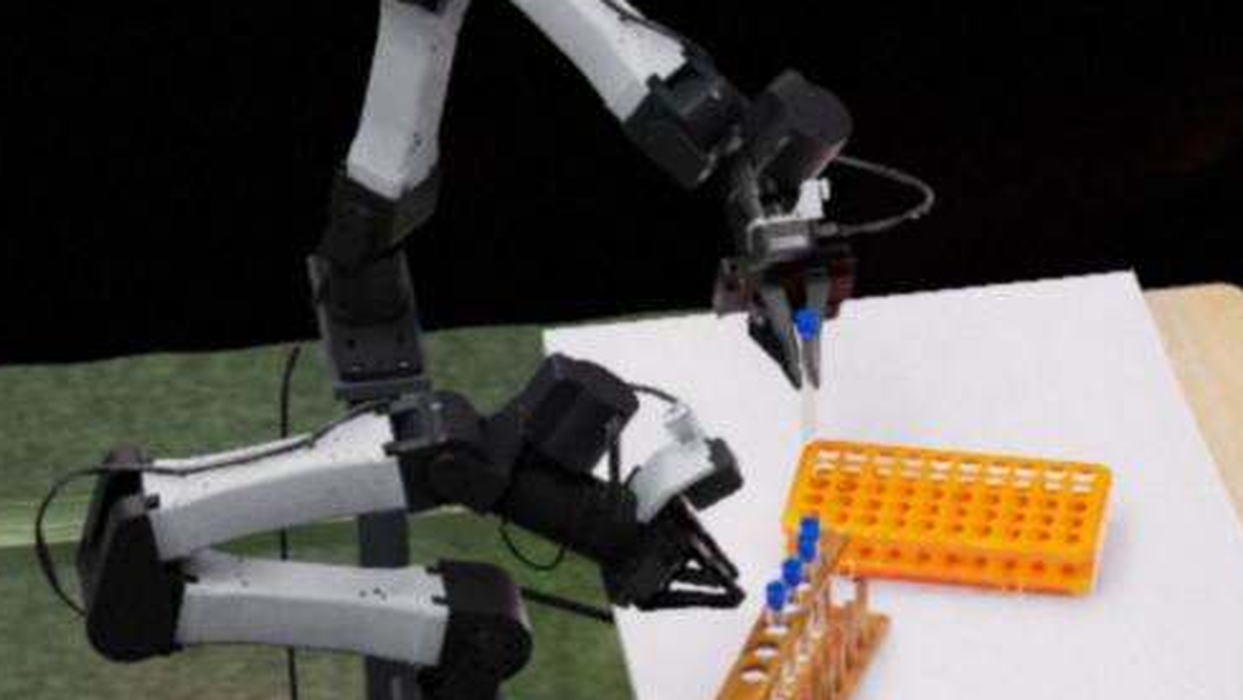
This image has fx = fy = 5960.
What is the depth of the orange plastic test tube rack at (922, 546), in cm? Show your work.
Real size ≈ 24.5 cm
Edge pixels: (786, 503), (1105, 532)
Apparent size = √((1105 − 786)² + (532 − 503)²) = 320 px
Distance from the camera = focal length × real size / apparent size = 5960 × 24.5 / 320 = 456.3 cm
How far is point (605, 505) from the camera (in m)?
4.232
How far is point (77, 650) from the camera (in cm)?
551.3
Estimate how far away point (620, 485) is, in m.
4.203
